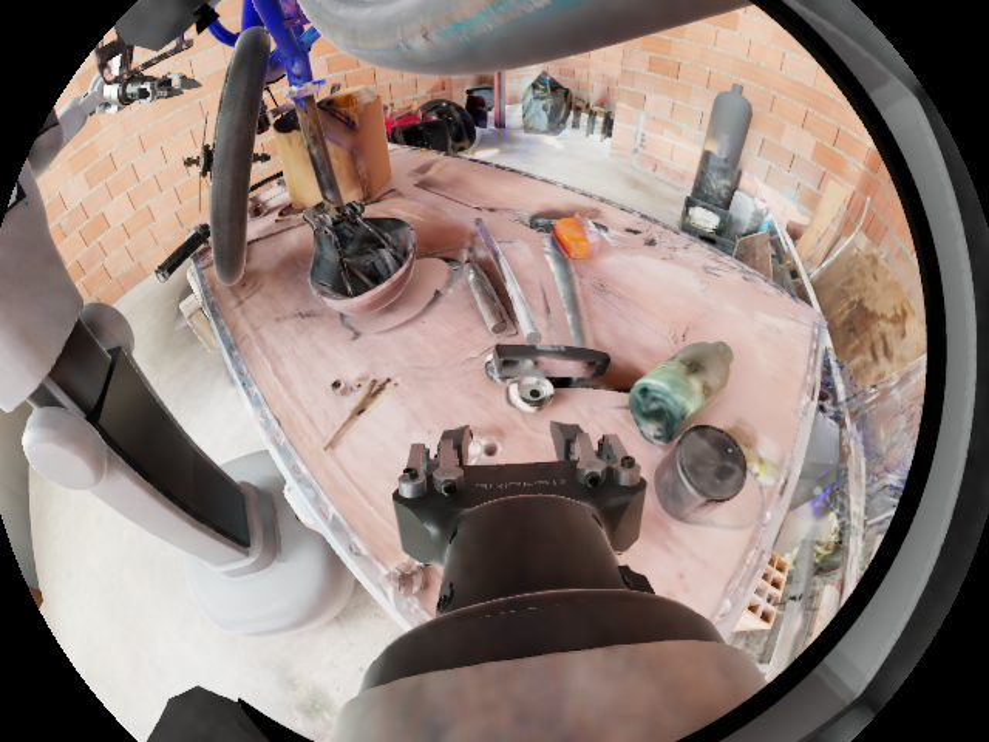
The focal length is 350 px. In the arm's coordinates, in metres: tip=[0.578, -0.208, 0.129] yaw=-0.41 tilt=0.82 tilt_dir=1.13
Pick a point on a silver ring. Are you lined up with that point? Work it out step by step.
Silver ring: pixel (526, 396)
Going straight down, the gripper lands at: (506, 461)
Offset right in the picture ≈ 0.020 m
Offset up in the picture ≈ 0.061 m
Picture right, in the arm's axes = (cos(yaw), sin(yaw)) = (cos(-0.41), sin(-0.41)) = (0.917, -0.399)
Picture up, in the arm's axes = (-sin(yaw), cos(yaw)) = (0.399, 0.917)
Move = offset right · picture right + offset up · picture up = 0.020 · (0.917, -0.399) + 0.061 · (0.399, 0.917) = (0.043, 0.048) m
New position = tip + move = (0.578, -0.208) + (0.043, 0.048) = (0.621, -0.160) m
Distance to move = √(0.043² + 0.048²) = 0.064 m
Lined up (within 0.02 m)? 0.064 ≥ 0.02, so no
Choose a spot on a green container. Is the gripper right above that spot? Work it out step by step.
Green container: pixel (696, 382)
Going straight down, the gripper lands at: (506, 461)
Offset right in the picture ≈ 0.159 m
Offset up in the picture ≈ 0.033 m
Picture right, in the arm's axes = (cos(yaw), sin(yaw)) = (cos(-0.41), sin(-0.41)) = (0.917, -0.399)
Picture up, in the arm's axes = (-sin(yaw), cos(yaw)) = (0.399, 0.917)
Move = offset right · picture right + offset up · picture up = 0.159 · (0.917, -0.399) + 0.033 · (0.399, 0.917) = (0.159, -0.033) m
New position = tip + move = (0.578, -0.208) + (0.159, -0.033) = (0.737, -0.241) m
Distance to move = √(0.159² + (-0.033)²) = 0.162 m
Lined up (within 0.02 m)? 0.162 ≥ 0.02, so no
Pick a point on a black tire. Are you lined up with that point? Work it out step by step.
Black tire: pixel (221, 212)
Going straight down, the gripper lands at: (506, 461)
Offset right in the picture ≈ -0.303 m
Offset up in the picture ≈ 0.203 m
Picture right, in the arm's axes = (cos(yaw), sin(yaw)) = (cos(-0.41), sin(-0.41)) = (0.917, -0.399)
Picture up, in the arm's axes = (-sin(yaw), cos(yaw)) = (0.399, 0.917)
Move = offset right · picture right + offset up · picture up = -0.303 · (0.917, -0.399) + 0.203 · (0.399, 0.917) = (-0.197, 0.307) m
New position = tip + move = (0.578, -0.208) + (-0.197, 0.307) = (0.381, 0.099) m
Distance to move = √((-0.197)² + 0.307²) = 0.365 m
Lined up (within 0.02 m)? 0.365 ≥ 0.02, so no
